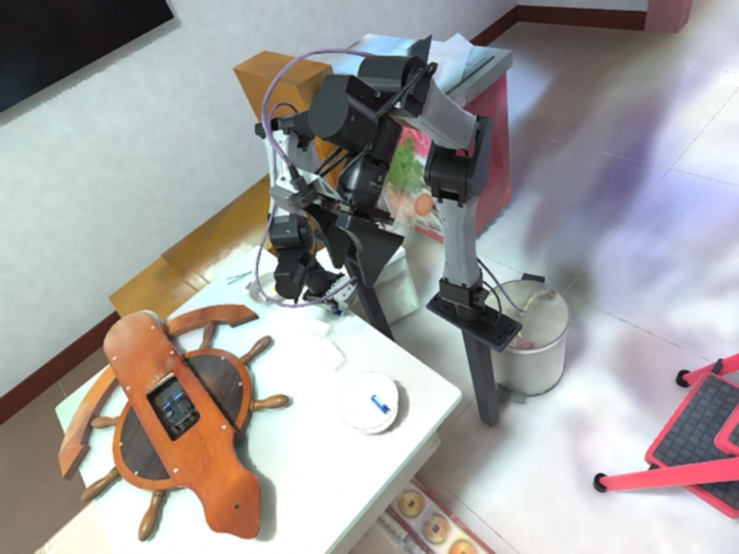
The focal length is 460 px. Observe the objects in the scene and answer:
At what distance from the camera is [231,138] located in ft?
7.071

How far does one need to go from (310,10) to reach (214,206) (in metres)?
1.037

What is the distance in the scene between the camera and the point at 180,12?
1.799m

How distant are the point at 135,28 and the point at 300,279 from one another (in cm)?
137.0

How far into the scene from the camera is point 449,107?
0.659 m

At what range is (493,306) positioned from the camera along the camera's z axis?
1360mm

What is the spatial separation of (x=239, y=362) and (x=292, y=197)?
2.261 ft

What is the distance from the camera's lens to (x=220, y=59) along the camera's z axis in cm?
197.4

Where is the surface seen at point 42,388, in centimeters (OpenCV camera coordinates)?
(-145.4, 49.5, 203.3)

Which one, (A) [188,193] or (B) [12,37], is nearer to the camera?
(B) [12,37]

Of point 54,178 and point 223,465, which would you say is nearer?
point 223,465

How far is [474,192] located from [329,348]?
1.653 feet

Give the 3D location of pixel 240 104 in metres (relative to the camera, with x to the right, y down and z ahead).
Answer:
(-0.599, -0.800, 2.116)

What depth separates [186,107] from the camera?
196.0 cm

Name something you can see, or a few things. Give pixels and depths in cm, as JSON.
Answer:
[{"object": "white charger", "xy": [328, 349], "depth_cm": 105.4}, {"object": "white round bowl", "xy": [370, 417], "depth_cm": 93.8}, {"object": "red folding step ladder", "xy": [708, 451], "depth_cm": 104.8}]

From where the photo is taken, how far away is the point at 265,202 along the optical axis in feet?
6.307

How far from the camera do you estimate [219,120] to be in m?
2.084

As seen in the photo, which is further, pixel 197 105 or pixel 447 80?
pixel 197 105
